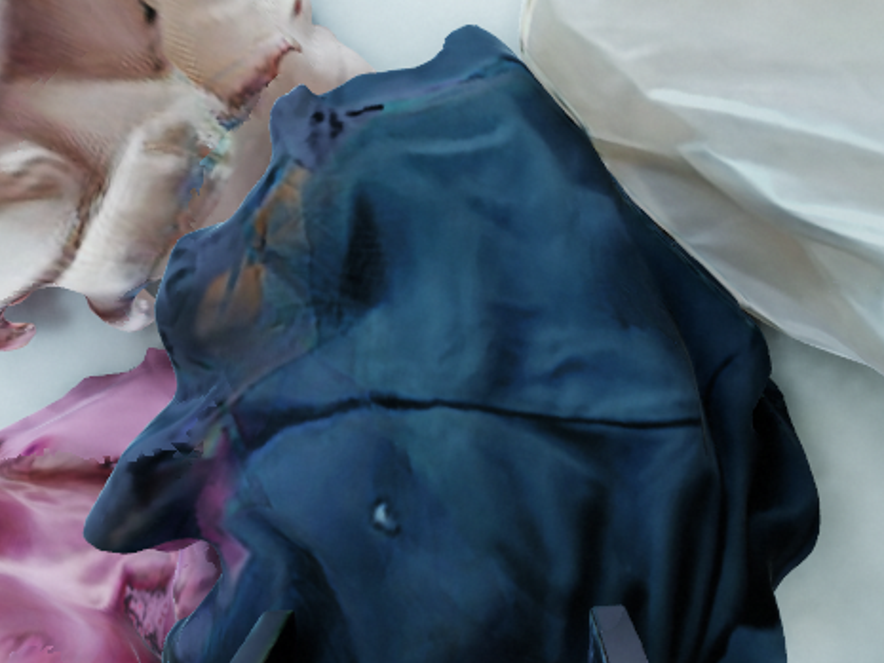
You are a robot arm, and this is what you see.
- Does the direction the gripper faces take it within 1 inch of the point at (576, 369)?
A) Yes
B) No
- B
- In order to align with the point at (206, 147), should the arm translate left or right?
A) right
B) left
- B
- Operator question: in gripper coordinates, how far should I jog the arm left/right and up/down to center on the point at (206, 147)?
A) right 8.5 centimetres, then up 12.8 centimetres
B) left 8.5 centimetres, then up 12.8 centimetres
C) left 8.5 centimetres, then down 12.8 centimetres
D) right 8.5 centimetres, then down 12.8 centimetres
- B
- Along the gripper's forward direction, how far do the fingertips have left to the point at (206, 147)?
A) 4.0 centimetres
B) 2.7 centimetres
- A
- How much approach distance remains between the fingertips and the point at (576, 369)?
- 1.4 centimetres
